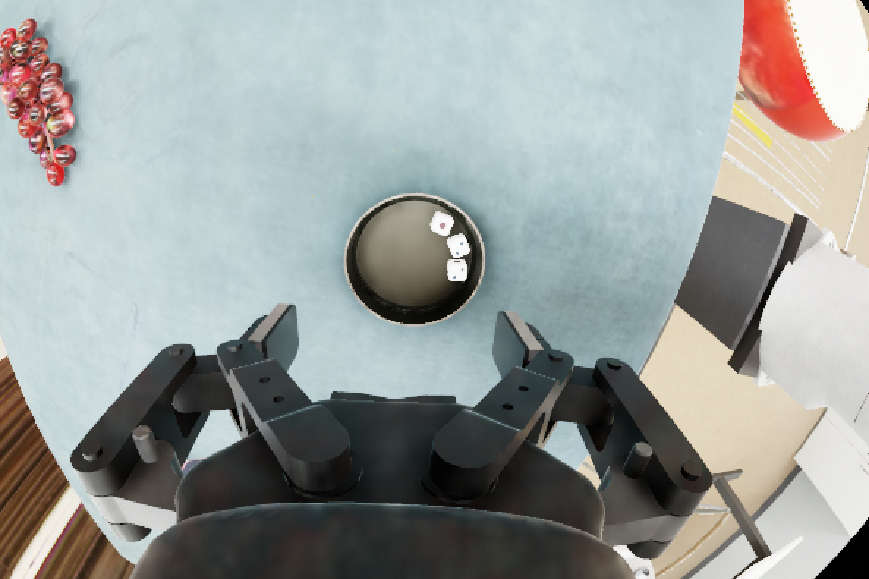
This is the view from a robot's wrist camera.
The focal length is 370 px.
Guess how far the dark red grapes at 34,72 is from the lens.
I'd estimate 0.150 m.
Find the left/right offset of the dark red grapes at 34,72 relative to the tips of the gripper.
0.275 m left, roughly.
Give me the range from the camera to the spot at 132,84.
Looks like 0.184 m.
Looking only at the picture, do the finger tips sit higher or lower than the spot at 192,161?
The finger tips are lower in the picture.
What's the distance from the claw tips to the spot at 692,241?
Approximately 0.242 m.
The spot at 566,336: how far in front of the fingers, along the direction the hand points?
About 0.091 m, forward only.
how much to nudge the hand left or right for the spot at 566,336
0.124 m right, more or less.
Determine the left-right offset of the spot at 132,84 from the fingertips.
Roughly 0.182 m left.
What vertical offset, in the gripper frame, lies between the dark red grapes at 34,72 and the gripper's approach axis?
Just 0.171 m up.
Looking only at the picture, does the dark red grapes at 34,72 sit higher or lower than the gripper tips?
In the picture, the dark red grapes at 34,72 appears higher than the gripper tips.
